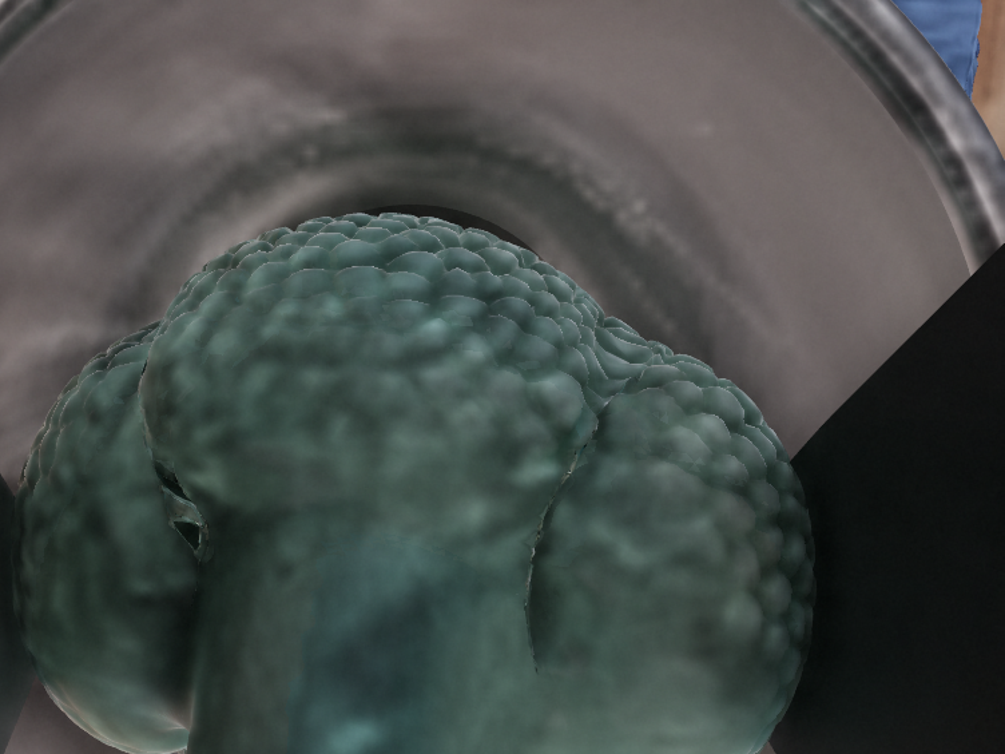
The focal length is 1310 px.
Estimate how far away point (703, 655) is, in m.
0.07
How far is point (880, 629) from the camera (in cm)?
7.2
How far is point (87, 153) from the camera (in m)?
0.11
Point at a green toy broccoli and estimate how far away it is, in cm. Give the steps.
Location: (213, 588)
Endpoints: (17, 491), (803, 491)
Size in the image = 803 − 17 = 786 px
Actual size ≈ 4.8 cm
Depth = focal length × actual size ÷ size in the image = 1310 × 4.8 ÷ 786 = 8.0 cm
